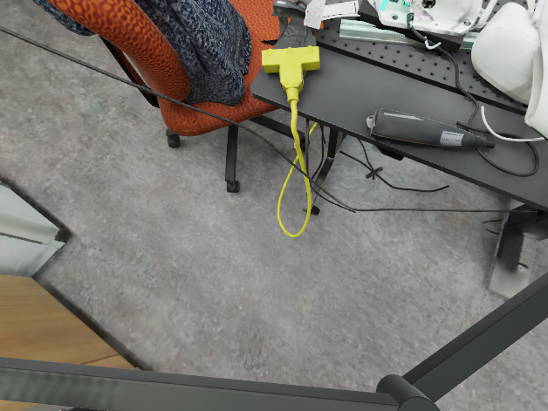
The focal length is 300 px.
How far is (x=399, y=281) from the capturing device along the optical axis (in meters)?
1.152

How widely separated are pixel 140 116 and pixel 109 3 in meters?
1.049

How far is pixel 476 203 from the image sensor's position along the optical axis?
1203 millimetres

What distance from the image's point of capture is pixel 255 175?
137.2cm

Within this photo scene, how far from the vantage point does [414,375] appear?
0.214 meters

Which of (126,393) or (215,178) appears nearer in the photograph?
(126,393)

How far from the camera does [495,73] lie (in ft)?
1.585

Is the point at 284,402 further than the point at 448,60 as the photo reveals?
No

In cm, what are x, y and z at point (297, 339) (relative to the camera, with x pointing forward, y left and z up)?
(114.1, -10.0, -50.8)

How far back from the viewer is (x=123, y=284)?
4.249ft

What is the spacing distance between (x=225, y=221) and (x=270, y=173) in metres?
0.289

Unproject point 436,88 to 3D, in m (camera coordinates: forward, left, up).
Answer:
(0.546, -0.319, 0.226)

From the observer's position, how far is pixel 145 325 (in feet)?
4.048

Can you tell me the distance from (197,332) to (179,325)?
0.258 ft

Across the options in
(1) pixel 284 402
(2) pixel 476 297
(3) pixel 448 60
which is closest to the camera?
(1) pixel 284 402

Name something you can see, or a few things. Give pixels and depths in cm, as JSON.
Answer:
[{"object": "yellow power outlet block", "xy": [286, 65], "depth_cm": 56.0}]

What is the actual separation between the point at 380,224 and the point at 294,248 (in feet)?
1.241

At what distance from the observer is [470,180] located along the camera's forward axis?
492 millimetres
